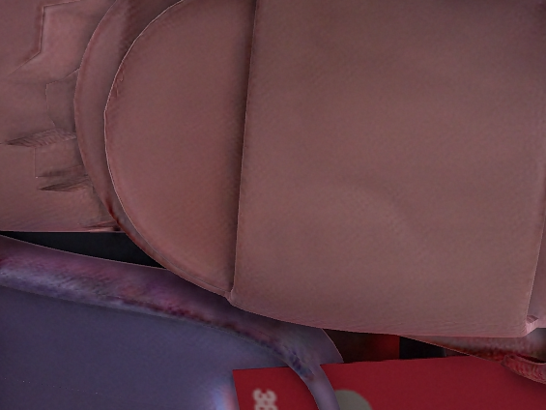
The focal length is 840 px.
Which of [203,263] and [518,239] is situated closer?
[518,239]

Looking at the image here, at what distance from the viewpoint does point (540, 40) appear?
0.618ft

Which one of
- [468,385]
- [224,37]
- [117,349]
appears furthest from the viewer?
[117,349]

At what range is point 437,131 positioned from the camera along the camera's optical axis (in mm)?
193

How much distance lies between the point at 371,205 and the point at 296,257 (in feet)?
0.079

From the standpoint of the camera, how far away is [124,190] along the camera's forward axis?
221 millimetres

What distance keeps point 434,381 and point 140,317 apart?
9.1cm

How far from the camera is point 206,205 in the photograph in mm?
225

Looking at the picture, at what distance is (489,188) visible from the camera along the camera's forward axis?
7.53 inches

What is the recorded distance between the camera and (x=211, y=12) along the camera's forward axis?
0.703 ft

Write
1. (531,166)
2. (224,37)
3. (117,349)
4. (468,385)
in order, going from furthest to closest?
(117,349) > (468,385) > (224,37) > (531,166)

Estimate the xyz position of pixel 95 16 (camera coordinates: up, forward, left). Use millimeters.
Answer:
(50, 226, 48)

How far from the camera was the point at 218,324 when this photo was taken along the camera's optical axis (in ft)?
0.814

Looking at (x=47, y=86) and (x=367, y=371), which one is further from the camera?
(x=367, y=371)

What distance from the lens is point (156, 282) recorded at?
259 millimetres

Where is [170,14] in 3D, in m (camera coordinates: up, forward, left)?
(0.049, 0.214, 0.026)

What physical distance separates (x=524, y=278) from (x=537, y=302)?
3.5 cm

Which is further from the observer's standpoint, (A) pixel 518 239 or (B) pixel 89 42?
(B) pixel 89 42

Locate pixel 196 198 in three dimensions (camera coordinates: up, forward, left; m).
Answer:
(0.002, 0.224, 0.020)

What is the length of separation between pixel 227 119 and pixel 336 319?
0.059 meters

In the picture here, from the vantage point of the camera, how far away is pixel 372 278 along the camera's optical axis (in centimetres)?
20.7

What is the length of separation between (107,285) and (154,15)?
85 millimetres
